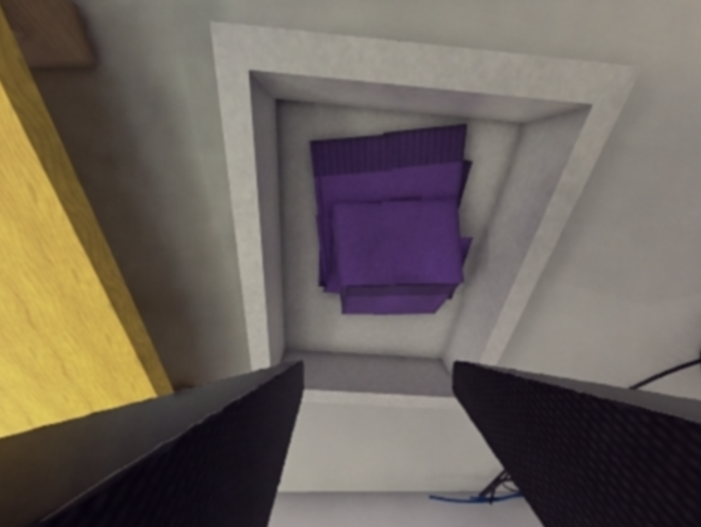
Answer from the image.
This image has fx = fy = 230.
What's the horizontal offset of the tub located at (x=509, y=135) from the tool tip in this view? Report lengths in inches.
Maybe 6.0 in right.
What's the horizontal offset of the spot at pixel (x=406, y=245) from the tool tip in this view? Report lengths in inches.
Maybe 2.1 in right.
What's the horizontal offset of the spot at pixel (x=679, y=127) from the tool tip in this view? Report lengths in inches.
Maybe 12.7 in right.
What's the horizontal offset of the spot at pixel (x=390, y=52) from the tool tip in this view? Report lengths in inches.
Maybe 0.7 in right.
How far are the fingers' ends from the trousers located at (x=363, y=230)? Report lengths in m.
The fingertips are 0.178 m from the trousers located at (x=363, y=230).
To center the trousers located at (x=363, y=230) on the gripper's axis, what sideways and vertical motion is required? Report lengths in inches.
The sideways and vertical offset from the gripper's axis to the trousers located at (x=363, y=230) is 0.3 in right and 3.1 in up.
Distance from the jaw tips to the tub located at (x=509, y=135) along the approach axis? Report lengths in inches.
Something like 6.1 in.
